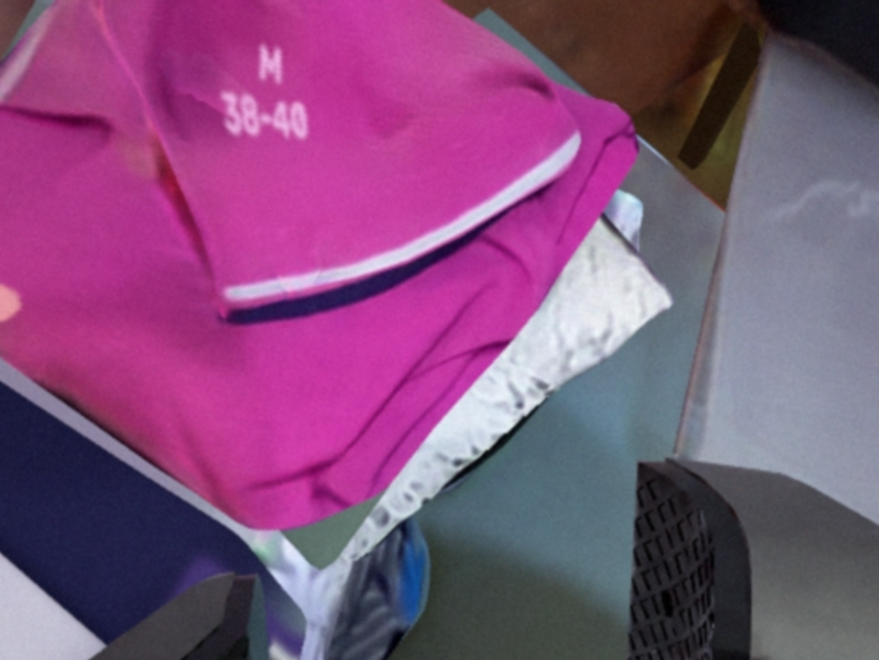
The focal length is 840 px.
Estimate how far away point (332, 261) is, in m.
0.24
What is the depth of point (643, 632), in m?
0.08
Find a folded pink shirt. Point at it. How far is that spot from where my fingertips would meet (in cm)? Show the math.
Where the fingertips would meet: at (451, 610), depth ~ 10.4 cm
Folded pink shirt: at (413, 164), depth ~ 25.2 cm
Ahead = object depth - fingertip depth = 25.2 - 10.4 = 14.8 cm
Right of the fingertips ~ -2.1 cm
Down from the fingertips ~ -9.8 cm
Straight-line distance = sqrt(ahead**2 + right**2 + down**2) = sqrt(14.8**2 + (-2.1)**2 + (-9.8)**2) = 17.9 cm
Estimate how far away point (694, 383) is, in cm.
37.8
